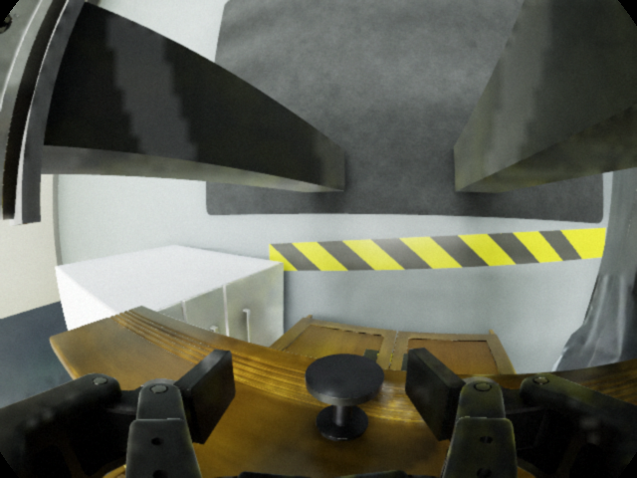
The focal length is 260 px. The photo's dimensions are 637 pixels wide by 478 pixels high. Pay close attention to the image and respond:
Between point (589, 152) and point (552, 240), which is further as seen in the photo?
point (552, 240)

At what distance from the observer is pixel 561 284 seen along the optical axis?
0.584m

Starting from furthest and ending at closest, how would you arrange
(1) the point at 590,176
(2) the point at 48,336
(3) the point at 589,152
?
(2) the point at 48,336
(1) the point at 590,176
(3) the point at 589,152

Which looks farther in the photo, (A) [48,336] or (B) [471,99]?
(A) [48,336]

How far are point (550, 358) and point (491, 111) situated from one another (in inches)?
35.10

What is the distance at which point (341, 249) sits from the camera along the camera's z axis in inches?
33.32

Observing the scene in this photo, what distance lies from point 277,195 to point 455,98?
0.675 metres

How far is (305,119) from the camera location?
2.736 feet

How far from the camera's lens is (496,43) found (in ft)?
1.834

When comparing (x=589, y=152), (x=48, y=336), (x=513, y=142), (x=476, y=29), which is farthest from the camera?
(x=48, y=336)

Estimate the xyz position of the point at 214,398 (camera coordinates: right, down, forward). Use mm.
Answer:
(-36, 55, 74)

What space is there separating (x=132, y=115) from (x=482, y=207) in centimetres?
80.9

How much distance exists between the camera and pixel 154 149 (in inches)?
7.91

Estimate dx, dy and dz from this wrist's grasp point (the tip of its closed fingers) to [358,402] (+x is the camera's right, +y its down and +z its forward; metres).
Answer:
(0.019, 0.023, 0.006)

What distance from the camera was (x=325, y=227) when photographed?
0.858 metres

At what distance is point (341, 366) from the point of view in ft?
0.452

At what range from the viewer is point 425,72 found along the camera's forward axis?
670mm

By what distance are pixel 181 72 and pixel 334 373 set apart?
302mm

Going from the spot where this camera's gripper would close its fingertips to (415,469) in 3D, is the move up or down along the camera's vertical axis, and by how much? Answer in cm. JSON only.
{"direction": "down", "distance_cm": 6.3}

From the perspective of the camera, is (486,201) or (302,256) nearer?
(486,201)

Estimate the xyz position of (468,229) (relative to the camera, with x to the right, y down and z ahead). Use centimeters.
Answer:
(44.3, -2.8, 69.6)

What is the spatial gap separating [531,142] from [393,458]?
26.6cm

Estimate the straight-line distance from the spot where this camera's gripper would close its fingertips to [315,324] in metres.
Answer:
0.729

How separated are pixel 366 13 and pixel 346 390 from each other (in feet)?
3.534

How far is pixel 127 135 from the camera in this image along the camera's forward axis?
171 millimetres

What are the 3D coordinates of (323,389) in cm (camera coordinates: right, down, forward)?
(0.3, 7.5, 11.7)

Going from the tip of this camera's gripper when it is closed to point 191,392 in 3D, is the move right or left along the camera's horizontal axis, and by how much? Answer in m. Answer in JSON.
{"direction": "left", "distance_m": 0.037}
